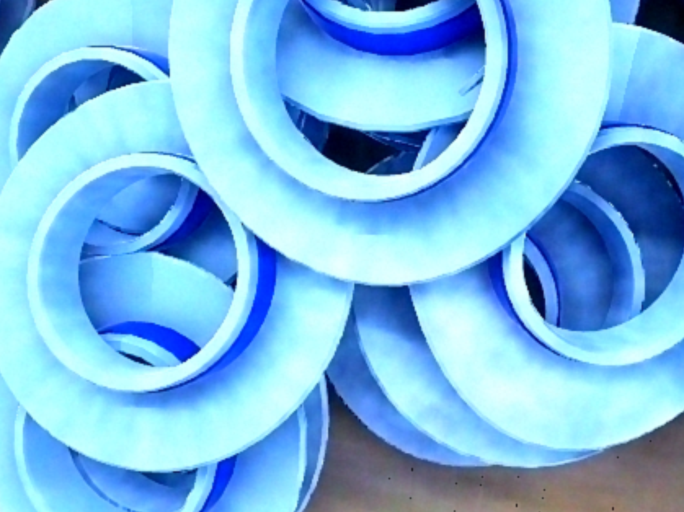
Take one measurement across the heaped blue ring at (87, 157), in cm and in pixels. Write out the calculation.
True size ~ 13.2 cm
Edge pixels: (20, 161), (268, 433)
Apparent size = sqrt((268 - 20)**2 + (433 - 161)**2) = 368 px
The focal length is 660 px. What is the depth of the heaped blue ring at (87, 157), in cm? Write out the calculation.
Distance = focal length * true size / apparent size = 660 * 13.2 / 368 = 23.7 cm
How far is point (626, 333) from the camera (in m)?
0.224
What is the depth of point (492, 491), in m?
0.300
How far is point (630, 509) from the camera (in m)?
0.289
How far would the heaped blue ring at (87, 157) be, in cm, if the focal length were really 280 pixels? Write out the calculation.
Distance = focal length * true size / apparent size = 280 * 13.2 / 368 = 10.0 cm
